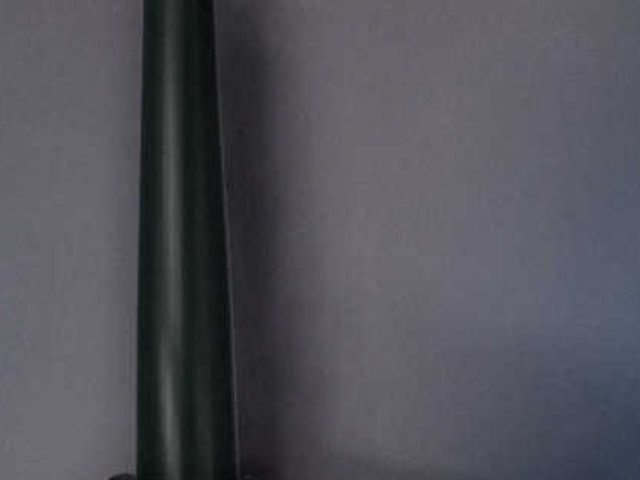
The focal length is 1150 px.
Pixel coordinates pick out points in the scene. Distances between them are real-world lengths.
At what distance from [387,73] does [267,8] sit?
0.020 m

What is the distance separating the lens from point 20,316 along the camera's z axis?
16.4 centimetres

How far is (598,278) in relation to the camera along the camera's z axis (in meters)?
0.162

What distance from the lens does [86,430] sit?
16.2 centimetres

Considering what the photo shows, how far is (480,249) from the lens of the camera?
0.163 m

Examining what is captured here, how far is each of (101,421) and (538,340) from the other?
2.48 inches

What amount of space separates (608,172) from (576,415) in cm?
3.4

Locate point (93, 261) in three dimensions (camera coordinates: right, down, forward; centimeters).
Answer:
(-3.3, 0.3, 16.5)

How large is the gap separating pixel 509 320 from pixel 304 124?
4.0cm

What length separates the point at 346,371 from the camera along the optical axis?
0.532 feet

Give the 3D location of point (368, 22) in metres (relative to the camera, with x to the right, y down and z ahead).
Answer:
(0.007, -0.031, 0.167)

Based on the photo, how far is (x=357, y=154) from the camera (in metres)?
0.165

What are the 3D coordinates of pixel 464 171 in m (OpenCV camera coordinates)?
(0.020, -0.010, 0.164)

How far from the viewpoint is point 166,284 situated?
0.455 feet

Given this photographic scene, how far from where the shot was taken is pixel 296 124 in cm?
16.6

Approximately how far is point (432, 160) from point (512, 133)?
0.012m

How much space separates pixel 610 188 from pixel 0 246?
0.087 meters

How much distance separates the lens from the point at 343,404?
0.162 meters
